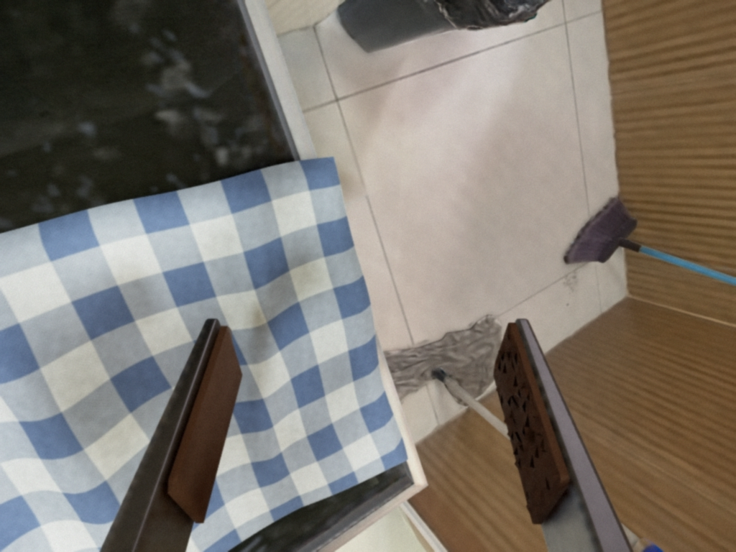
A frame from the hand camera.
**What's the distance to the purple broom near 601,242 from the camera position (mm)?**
1450 mm.

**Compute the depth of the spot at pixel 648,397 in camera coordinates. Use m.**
1.263 m.

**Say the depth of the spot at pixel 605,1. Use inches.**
51.6 in.

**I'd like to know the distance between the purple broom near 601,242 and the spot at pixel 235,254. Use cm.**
150.3 cm.

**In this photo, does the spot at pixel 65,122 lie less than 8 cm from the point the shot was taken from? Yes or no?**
No.

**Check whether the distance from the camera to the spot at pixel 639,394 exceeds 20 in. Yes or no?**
Yes.

